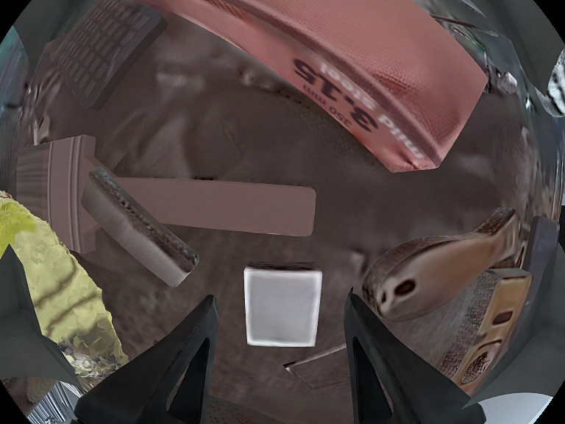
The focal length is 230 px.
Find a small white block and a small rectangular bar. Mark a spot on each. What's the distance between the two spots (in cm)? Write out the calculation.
Small white block: pixel (279, 305), depth ≈ 9.9 cm
Small rectangular bar: pixel (178, 258), depth ≈ 9.5 cm
Difference across the image ≈ 5.1 cm
Depth difference = 9.9 - 9.5 = 0.4 cm
Distance = √(difference across the image² + depth difference²) = √(5.1² + 0.4²) = 5.1 cm
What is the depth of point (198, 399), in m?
0.067
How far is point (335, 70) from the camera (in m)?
0.063
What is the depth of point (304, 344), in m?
0.101
